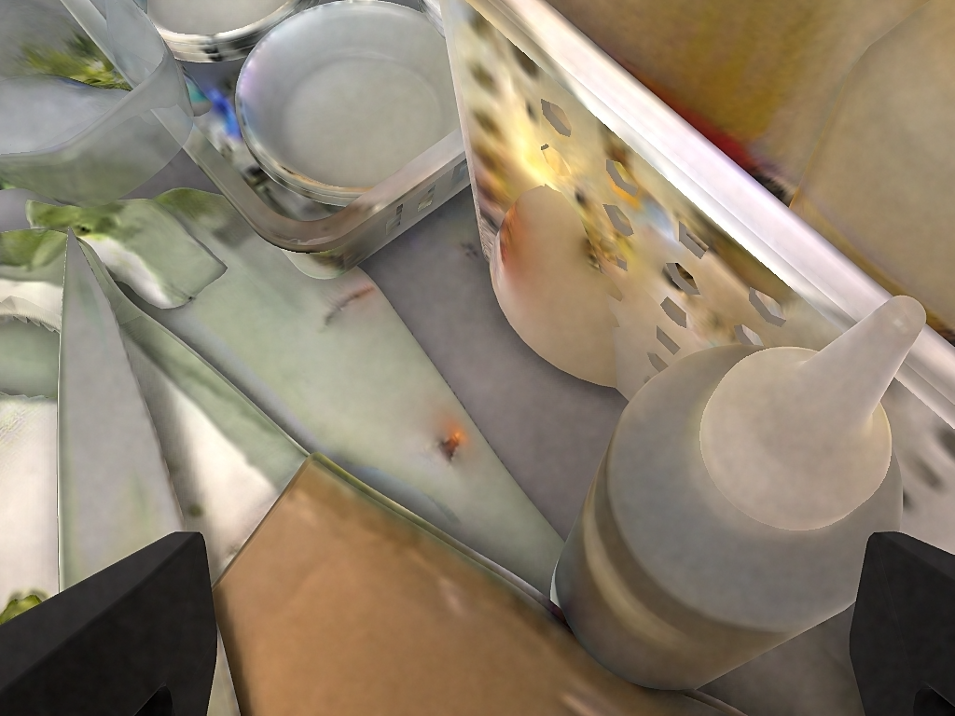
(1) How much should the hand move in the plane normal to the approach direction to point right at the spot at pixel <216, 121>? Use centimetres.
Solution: left by 9.2 cm / down by 1.9 cm
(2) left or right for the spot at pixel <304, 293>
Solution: left
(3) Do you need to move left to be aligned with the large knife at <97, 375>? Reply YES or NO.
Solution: YES
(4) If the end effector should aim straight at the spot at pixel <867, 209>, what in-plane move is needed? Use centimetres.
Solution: right by 6.1 cm / up by 0.8 cm
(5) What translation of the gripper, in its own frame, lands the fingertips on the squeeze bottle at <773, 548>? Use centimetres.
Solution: right by 4.1 cm / down by 3.5 cm / forward by 5.5 cm
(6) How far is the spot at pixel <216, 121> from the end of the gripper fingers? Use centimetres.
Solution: 28.5 cm
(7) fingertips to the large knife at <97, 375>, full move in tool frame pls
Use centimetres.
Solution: left by 10.5 cm / down by 6.1 cm / forward by 16.7 cm
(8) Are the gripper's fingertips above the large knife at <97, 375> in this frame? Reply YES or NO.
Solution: NO
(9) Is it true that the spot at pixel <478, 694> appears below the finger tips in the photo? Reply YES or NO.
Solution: YES
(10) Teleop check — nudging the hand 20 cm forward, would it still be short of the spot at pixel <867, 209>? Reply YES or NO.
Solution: NO
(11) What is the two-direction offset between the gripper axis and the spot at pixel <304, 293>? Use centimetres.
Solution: left by 5.8 cm / down by 5.9 cm
